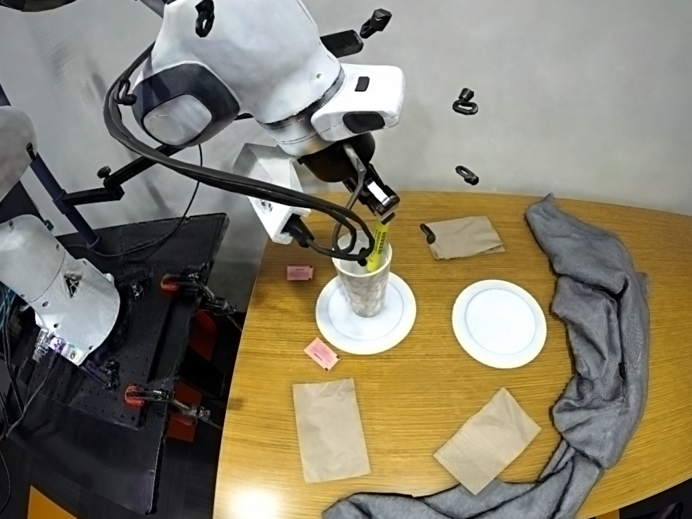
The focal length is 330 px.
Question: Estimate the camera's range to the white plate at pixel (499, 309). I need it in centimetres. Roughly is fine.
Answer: 55 centimetres

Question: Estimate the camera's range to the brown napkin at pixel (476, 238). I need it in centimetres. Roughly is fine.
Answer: 67 centimetres

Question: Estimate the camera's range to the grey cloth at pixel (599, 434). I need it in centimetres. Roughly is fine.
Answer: 34 centimetres

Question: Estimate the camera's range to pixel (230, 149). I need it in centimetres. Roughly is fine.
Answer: 77 centimetres

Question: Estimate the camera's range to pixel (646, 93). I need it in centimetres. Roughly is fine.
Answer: 47 centimetres

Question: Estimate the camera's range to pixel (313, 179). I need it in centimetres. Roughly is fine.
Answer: 83 centimetres

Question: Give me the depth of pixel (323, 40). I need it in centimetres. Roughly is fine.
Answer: 43 centimetres

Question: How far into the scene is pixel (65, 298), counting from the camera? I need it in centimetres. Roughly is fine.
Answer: 37 centimetres

